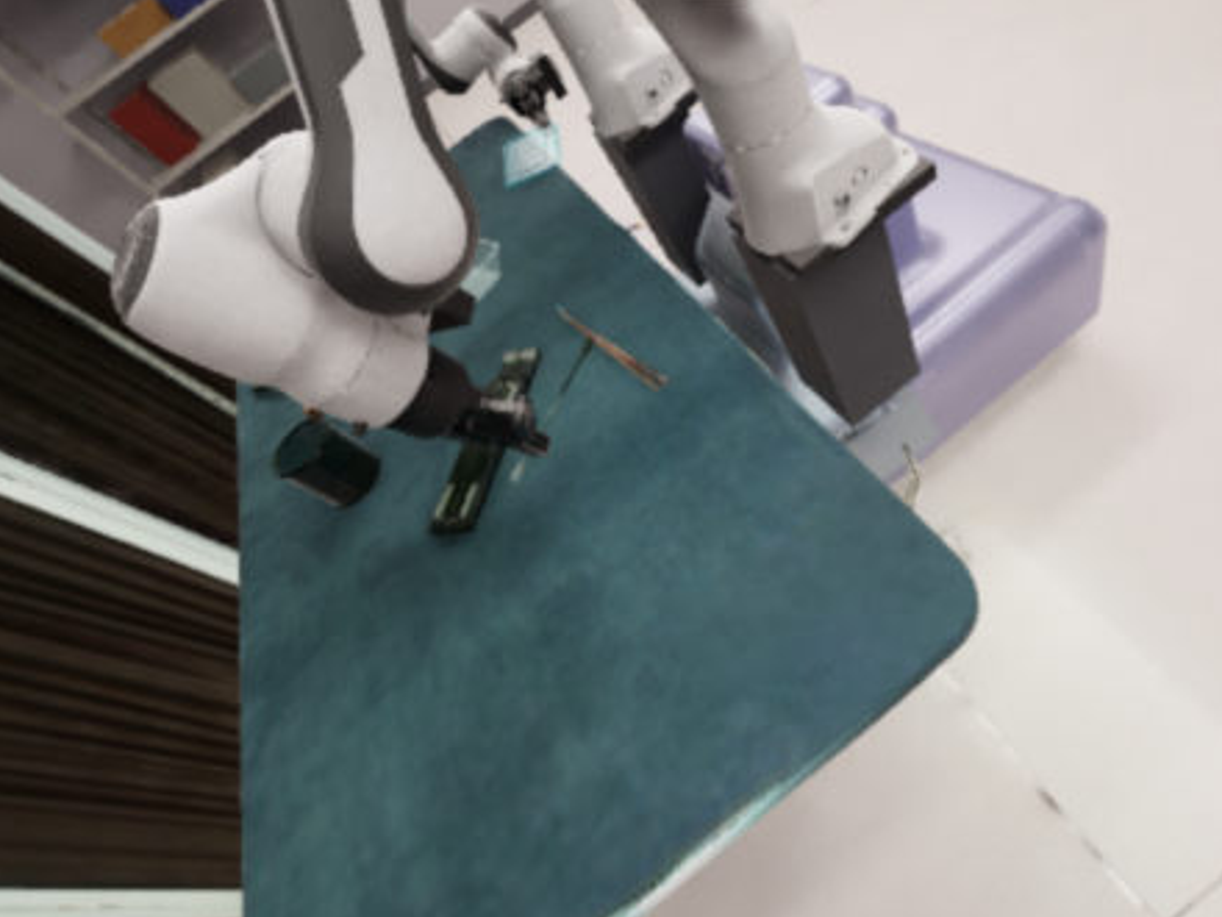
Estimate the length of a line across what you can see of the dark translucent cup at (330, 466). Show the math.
True span ≈ 13.0 cm
Edge pixels: (284, 436), (369, 492)
Span in the image = √((369 − 284)² + (492 − 436)²) = 102 px
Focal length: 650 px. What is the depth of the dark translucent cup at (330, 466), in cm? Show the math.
Depth = focal length × true span / span in the image = 650 × 13.0 / 102 = 82.8 cm
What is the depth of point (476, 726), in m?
0.619
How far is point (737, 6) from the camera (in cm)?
63.3
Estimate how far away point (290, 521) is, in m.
0.914
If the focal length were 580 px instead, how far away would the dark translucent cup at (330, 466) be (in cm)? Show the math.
Depth = focal length × true span / span in the image = 580 × 13.0 / 102 = 73.9 cm
